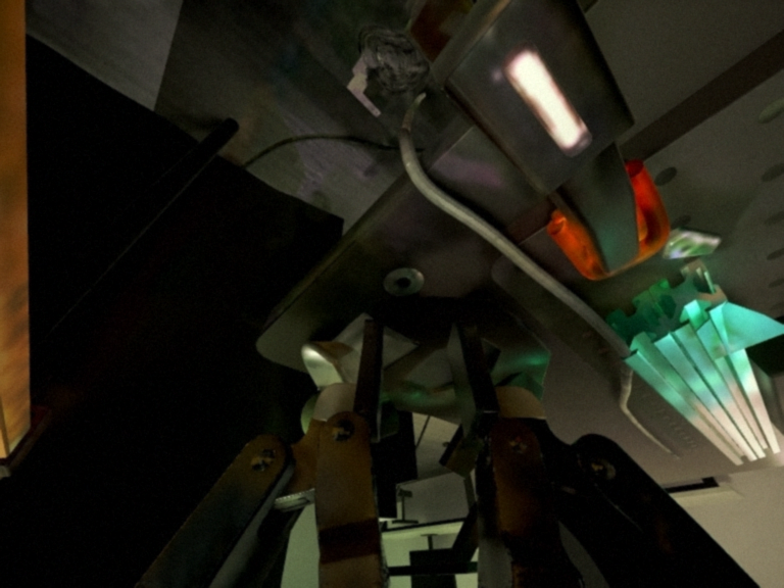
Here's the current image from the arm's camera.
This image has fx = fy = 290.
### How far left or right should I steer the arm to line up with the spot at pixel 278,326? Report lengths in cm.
Estimate: 7.5 cm left.

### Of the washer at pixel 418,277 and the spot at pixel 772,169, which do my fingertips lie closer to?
The washer at pixel 418,277 is nearest.

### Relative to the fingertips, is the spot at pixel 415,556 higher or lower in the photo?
In the photo, the spot at pixel 415,556 appears lower than the fingertips.

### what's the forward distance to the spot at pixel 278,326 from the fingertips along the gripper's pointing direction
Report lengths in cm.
3.5 cm ahead.

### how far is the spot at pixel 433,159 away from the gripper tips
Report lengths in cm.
Approximately 6.4 cm.

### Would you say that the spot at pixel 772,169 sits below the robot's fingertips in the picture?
No.

